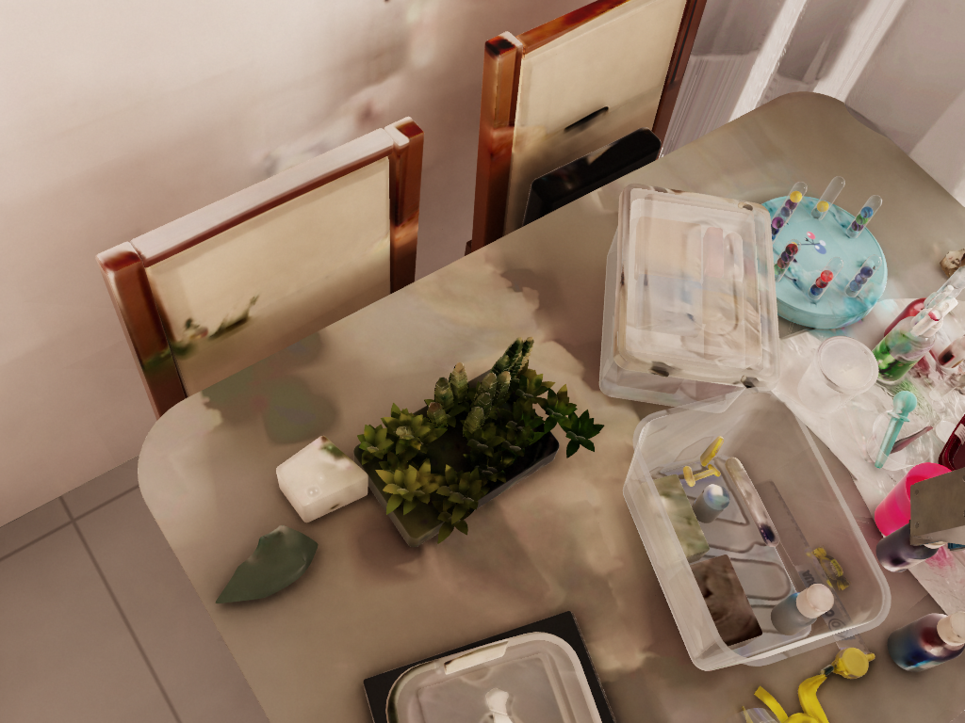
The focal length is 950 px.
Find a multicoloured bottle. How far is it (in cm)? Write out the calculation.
Pixel: (922, 650)
Edge pixels: (914, 621), (934, 665)
Span in pixels = √((934 - 914)² + (665 - 621)²) = 48 px
Physical span ≈ 4.4 cm
Depth = focal length · physical span / span in pixels = 950 · 4.4 / 48 = 87.1 cm
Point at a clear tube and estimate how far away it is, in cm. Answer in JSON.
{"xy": [869, 263], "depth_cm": 108.0}
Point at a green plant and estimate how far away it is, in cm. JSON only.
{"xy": [433, 452], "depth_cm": 95.5}
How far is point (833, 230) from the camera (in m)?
1.182
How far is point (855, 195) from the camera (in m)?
1.246
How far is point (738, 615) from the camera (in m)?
0.898
